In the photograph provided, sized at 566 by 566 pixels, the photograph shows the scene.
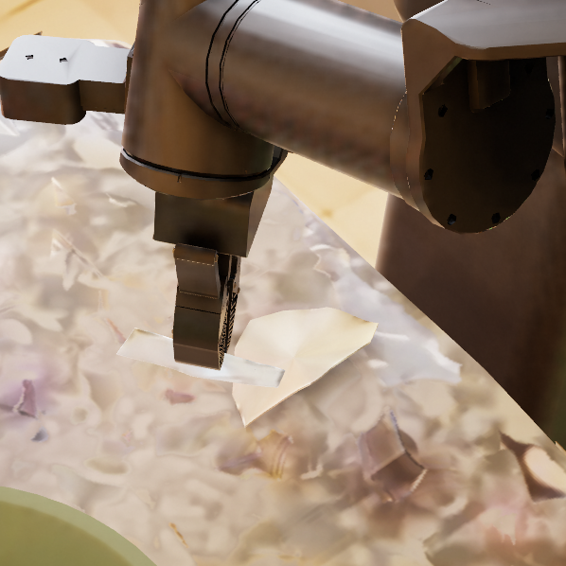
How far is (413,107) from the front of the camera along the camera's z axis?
1015 mm

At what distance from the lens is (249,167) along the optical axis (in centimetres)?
117.4

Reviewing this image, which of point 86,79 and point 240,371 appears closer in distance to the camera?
point 86,79

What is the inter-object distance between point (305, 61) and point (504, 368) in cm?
62.9

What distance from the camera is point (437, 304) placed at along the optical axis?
170.1 centimetres

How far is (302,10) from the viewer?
1105 millimetres

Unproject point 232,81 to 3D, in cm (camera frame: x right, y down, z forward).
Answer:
(-2.4, -9.5, 111.8)

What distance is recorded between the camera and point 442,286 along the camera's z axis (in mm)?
1685

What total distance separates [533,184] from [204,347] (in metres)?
0.349

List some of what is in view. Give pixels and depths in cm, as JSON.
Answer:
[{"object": "cream flat scrap", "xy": [313, 350], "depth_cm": 152.6}, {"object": "white wrapper", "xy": [241, 367], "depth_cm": 140.9}]

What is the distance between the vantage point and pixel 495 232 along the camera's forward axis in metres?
1.604

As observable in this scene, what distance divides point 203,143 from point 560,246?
1.517 feet

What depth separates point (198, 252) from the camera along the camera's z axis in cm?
130.5

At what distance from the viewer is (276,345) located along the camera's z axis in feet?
5.021

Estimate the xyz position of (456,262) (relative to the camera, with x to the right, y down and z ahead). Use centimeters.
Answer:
(12.1, -1.4, 165.7)

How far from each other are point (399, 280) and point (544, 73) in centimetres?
67.5

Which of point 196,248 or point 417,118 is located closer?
point 417,118

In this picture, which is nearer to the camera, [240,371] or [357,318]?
[240,371]
